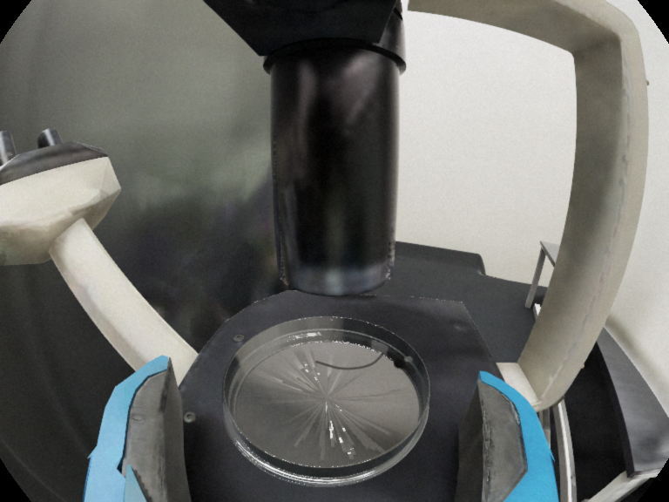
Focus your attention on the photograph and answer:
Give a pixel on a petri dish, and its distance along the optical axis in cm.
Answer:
(342, 417), 10.7 cm

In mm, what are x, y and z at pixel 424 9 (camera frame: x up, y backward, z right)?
(104, -79, 39)

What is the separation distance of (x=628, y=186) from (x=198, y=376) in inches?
9.14

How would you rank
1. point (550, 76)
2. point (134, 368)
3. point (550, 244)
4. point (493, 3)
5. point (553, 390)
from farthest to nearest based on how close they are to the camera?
point (550, 76), point (550, 244), point (134, 368), point (553, 390), point (493, 3)

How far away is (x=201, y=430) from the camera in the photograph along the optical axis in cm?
9.4

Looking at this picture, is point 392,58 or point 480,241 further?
point 480,241

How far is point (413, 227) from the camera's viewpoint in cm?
84.8

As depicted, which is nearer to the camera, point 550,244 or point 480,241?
point 550,244

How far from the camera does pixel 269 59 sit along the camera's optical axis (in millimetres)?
70

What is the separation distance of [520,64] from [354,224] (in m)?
0.892

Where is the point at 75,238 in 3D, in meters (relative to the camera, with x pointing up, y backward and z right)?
(0.009, -0.130, -0.184)

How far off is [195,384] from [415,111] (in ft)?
2.773

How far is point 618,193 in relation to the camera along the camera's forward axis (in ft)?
0.222

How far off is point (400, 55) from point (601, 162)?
104 mm

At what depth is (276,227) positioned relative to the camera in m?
0.092

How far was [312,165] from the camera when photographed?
7.4 centimetres

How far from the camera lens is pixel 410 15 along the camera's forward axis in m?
0.608

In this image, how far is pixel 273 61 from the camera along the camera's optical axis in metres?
0.071
